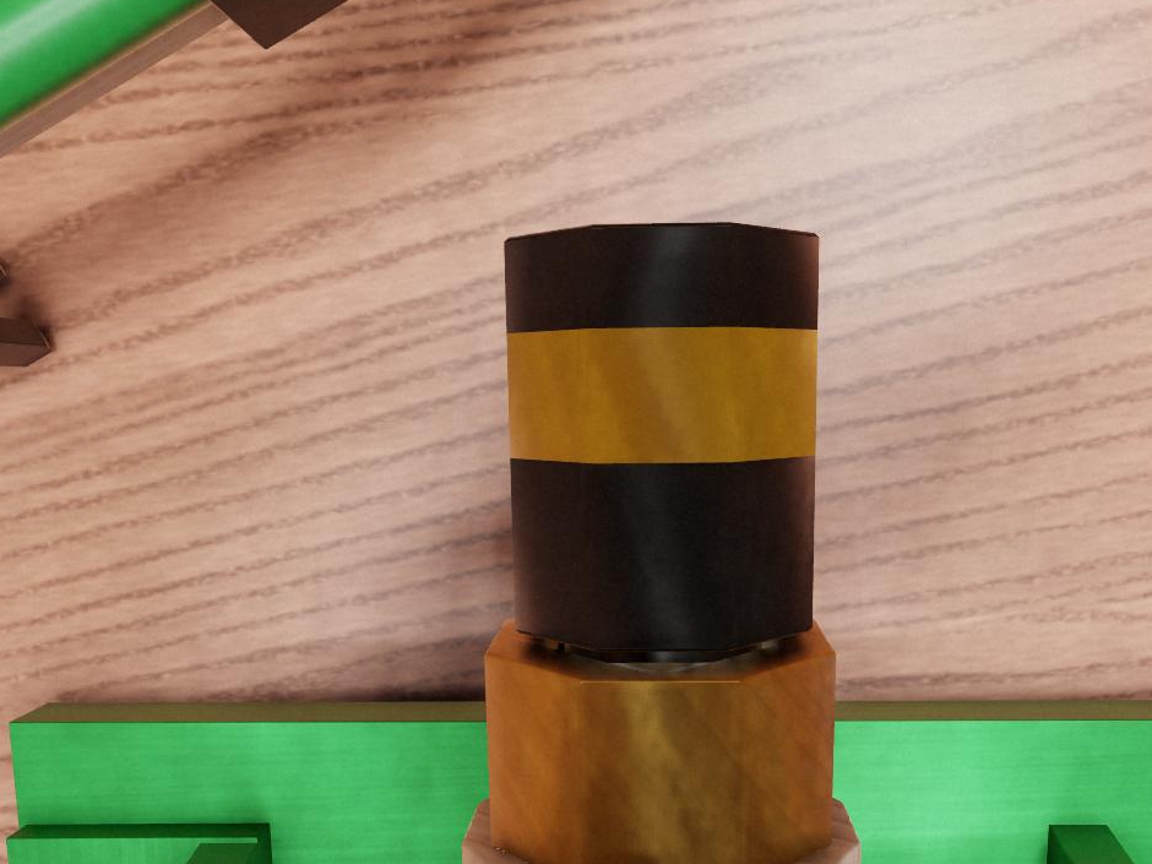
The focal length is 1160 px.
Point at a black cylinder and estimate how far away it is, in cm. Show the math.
Location: (614, 428)
Endpoints: (510, 442), (816, 442)
Span in pixels = 816 − 510 = 306 px
Physical span ≈ 2.0 cm
Depth = focal length × physical span ÷ span in pixels = 1160 × 2.0 ÷ 306 = 7.6 cm
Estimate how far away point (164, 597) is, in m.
0.255
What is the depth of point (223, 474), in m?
0.251
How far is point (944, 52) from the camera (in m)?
0.233
